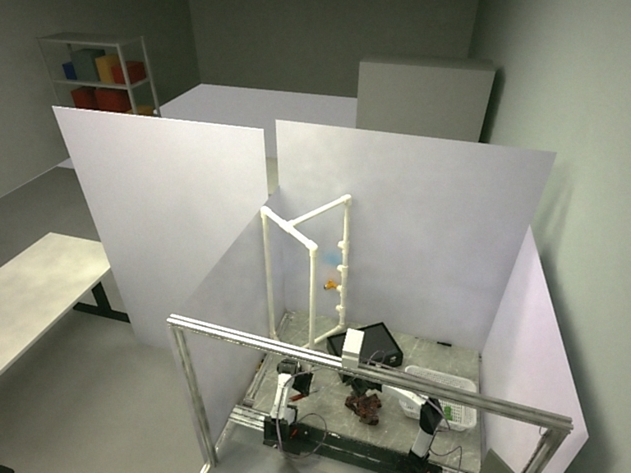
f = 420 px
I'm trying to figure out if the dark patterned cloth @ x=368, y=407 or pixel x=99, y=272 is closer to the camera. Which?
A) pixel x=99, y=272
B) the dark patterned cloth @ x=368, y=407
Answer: B)
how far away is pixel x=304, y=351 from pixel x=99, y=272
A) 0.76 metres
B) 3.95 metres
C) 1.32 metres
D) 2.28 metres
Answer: D)
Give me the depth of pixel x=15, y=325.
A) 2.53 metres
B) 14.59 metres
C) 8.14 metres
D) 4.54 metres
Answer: A)
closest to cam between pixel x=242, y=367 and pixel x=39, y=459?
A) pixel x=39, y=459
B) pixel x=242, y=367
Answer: B)
